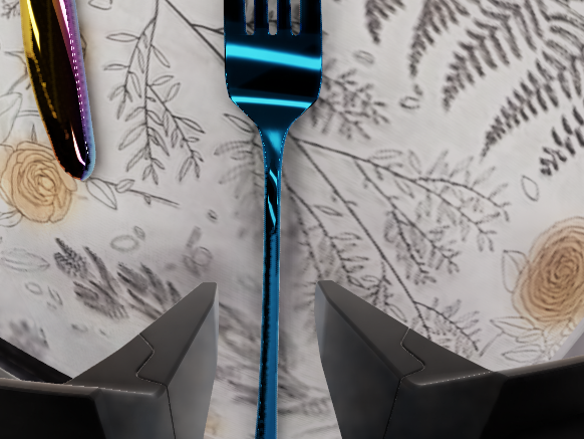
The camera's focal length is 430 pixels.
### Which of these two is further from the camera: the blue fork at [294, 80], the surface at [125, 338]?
the surface at [125, 338]

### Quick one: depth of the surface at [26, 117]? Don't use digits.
one hundred seven millimetres

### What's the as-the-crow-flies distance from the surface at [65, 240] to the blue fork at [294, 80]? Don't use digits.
eighty-four millimetres

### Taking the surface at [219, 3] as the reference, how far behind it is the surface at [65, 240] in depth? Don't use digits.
twenty-two millimetres

